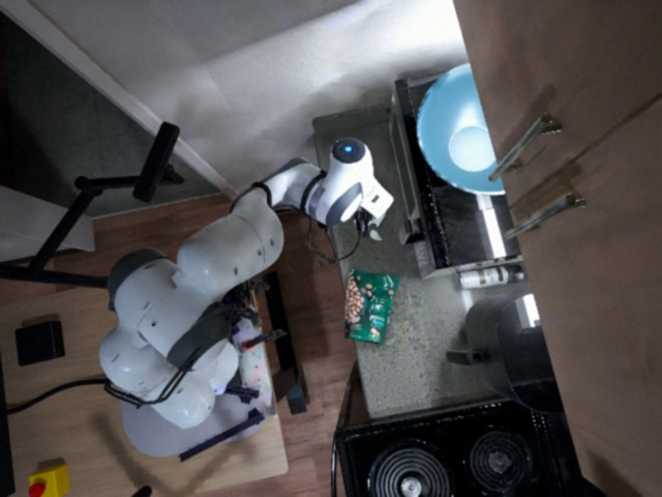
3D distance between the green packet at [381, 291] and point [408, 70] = 0.6 m
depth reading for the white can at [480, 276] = 1.2 m
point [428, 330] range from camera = 1.2 m
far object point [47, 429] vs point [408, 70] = point [47, 429]
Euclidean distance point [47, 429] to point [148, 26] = 1.2 m
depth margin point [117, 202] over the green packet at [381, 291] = 1.0 m
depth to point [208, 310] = 0.6 m
